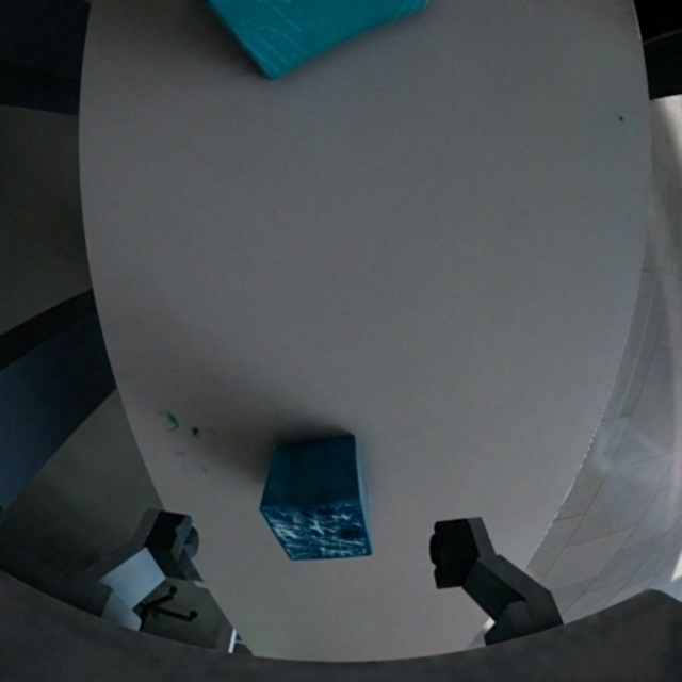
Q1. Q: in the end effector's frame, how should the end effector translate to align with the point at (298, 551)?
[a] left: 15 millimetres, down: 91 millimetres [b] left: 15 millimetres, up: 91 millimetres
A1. [a] left: 15 millimetres, down: 91 millimetres

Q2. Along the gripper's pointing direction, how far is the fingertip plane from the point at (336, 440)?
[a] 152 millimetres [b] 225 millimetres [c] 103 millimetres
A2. [c] 103 millimetres

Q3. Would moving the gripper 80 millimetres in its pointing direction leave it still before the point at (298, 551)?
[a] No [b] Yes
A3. [a] No

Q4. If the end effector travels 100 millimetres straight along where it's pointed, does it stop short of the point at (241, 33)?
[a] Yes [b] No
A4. [b] No

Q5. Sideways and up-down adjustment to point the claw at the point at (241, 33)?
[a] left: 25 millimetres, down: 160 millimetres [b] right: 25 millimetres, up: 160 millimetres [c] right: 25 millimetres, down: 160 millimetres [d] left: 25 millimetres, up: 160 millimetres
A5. [d] left: 25 millimetres, up: 160 millimetres

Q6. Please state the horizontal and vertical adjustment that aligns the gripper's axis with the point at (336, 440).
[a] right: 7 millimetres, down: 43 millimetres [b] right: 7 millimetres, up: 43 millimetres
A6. [a] right: 7 millimetres, down: 43 millimetres

